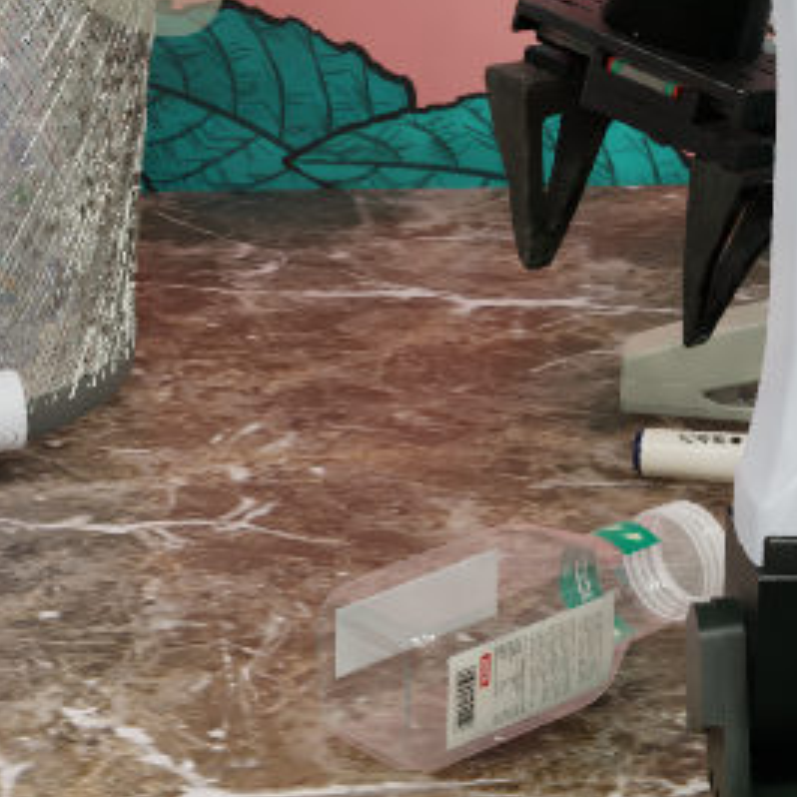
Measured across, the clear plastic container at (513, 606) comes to 0.2 ft.
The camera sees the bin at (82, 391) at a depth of 5.4 ft.
